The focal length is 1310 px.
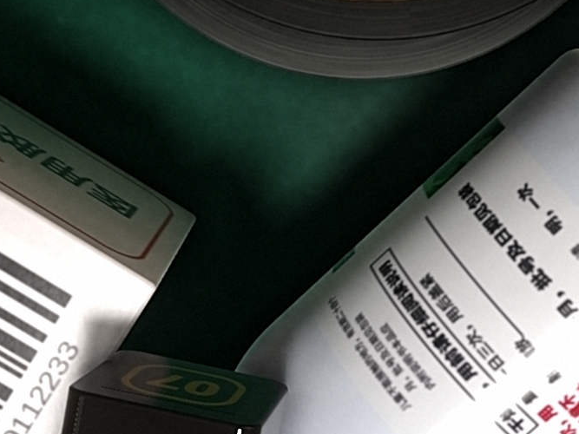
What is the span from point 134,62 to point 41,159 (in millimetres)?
20

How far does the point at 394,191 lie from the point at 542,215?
0.116ft

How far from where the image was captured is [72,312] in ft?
0.41

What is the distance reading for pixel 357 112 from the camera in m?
0.15

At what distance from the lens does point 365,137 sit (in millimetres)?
155

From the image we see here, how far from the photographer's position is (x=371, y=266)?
0.434 ft

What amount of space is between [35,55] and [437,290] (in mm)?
59

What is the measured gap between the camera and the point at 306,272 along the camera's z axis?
15.8 centimetres

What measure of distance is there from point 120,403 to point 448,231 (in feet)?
0.12

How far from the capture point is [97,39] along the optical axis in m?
0.15

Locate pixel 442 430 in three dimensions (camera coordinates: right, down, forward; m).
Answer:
(0.014, 0.020, 0.124)

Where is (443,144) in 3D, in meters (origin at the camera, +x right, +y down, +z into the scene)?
(0.018, -0.009, 0.155)

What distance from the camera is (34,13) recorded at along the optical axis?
0.504 ft

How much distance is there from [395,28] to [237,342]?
0.06 metres

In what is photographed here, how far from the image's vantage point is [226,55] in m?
0.15

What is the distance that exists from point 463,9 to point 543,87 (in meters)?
0.02

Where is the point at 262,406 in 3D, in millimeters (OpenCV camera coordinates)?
(-2, 17, 118)

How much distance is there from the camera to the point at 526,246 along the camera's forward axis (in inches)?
4.82
